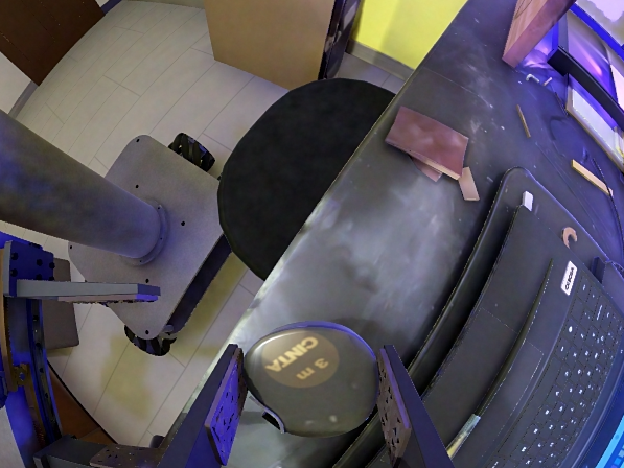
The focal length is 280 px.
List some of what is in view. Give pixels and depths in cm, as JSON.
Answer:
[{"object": "black tape measure", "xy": [322, 379], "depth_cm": 10.1}, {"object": "reddish-brown rectangular slab", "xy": [408, 131], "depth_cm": 22.0}, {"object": "white faced board", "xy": [588, 116], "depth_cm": 23.1}, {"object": "large wooden board", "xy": [523, 32], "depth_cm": 19.1}, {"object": "paintbrush", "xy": [453, 445], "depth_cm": 13.7}, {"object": "rectangular framed panel", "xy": [581, 77], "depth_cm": 22.6}]

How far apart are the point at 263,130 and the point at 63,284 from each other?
52.3 cm

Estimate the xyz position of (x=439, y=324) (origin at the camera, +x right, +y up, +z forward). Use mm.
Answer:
(88, -62, 175)

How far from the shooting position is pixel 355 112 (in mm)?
560

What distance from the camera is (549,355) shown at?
0.496 ft

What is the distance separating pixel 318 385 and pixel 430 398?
10.1cm

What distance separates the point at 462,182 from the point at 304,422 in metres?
0.211

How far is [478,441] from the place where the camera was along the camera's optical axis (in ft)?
0.461

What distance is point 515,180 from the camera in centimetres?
19.8

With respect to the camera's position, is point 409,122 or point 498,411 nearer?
point 498,411

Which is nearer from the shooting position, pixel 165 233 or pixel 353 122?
pixel 353 122

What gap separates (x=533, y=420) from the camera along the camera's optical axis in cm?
14.0

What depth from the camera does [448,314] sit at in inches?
6.98

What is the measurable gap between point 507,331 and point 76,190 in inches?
24.20

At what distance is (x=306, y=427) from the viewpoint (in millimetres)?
96

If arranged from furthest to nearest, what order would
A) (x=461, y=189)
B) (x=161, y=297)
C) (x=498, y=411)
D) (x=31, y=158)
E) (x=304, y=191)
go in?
(x=161, y=297) → (x=304, y=191) → (x=31, y=158) → (x=461, y=189) → (x=498, y=411)

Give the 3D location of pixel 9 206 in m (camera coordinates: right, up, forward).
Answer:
(-0.451, 0.049, 0.247)

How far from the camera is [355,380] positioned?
100mm
